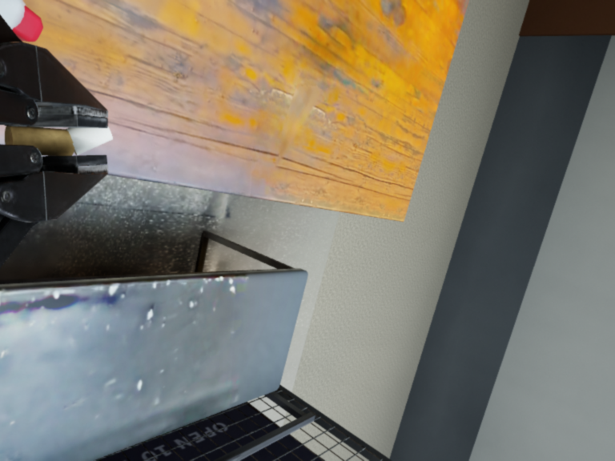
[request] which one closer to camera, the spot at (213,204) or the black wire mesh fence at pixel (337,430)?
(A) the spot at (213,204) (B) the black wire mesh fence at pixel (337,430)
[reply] B
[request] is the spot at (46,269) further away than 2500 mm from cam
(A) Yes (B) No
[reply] B
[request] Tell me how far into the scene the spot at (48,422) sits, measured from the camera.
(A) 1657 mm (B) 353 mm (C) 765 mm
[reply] C
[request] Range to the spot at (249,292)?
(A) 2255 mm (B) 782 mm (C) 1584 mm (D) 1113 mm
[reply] D
